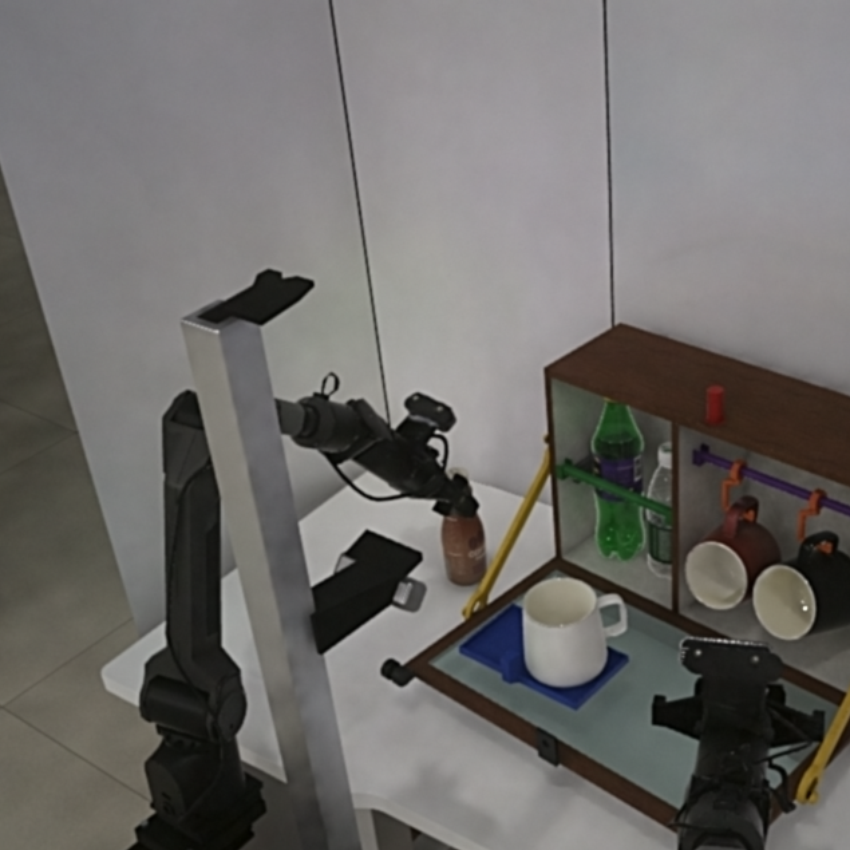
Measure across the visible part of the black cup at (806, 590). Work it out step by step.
Actual size ≈ 9.4 cm
Opposite edges: (786, 559), (833, 630)
Apparent size = sqrt((833 - 786)^2 + (630 - 559)^2) = 85 px
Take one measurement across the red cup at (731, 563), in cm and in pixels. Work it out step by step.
Actual size ≈ 11.3 cm
Opposite edges: (698, 600), (765, 527)
Apparent size = sqrt((765 - 698)^2 + (600 - 527)^2) = 99 px
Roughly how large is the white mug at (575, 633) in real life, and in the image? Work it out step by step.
Actual size ≈ 11.9 cm
Opposite edges: (573, 578), (577, 685)
Apparent size = sqrt((577 - 573)^2 + (685 - 578)^2) = 107 px
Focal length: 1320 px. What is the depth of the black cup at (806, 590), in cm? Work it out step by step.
Depth = focal length * actual size / apparent size = 1320 * 9.4 / 85 = 146.0 cm
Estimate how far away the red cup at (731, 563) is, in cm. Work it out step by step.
Depth = focal length * actual size / apparent size = 1320 * 11.3 / 99 = 150.7 cm
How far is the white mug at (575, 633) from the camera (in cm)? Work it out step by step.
Depth = focal length * actual size / apparent size = 1320 * 11.9 / 107 = 146.8 cm
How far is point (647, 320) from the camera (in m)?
1.639
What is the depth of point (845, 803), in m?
1.392
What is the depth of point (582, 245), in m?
1.641
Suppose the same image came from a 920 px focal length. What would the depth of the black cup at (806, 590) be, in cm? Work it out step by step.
Depth = focal length * actual size / apparent size = 920 * 9.4 / 85 = 101.7 cm
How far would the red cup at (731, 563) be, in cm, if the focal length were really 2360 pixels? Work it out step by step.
Depth = focal length * actual size / apparent size = 2360 * 11.3 / 99 = 269.4 cm
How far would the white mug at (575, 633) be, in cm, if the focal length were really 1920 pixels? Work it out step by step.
Depth = focal length * actual size / apparent size = 1920 * 11.9 / 107 = 213.5 cm
